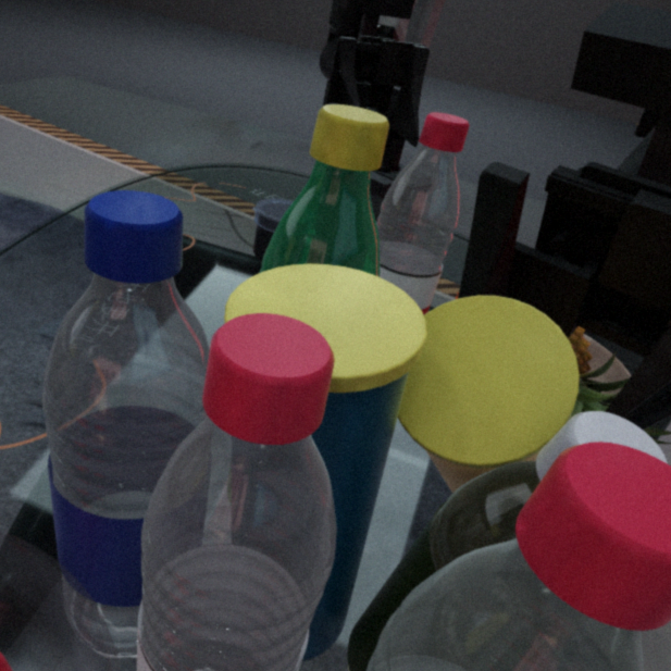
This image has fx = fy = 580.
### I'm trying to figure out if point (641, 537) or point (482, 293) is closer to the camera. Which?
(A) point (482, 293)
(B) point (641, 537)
B

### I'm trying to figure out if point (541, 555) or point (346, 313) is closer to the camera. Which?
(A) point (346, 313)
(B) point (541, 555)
B

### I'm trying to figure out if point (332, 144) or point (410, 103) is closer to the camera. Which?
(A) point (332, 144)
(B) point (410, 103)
A

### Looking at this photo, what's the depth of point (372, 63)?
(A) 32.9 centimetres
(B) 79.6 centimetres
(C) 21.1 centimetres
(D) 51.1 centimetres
B

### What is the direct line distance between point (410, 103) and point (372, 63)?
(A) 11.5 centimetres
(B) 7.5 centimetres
B

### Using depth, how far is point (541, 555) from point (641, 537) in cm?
1.8 centimetres

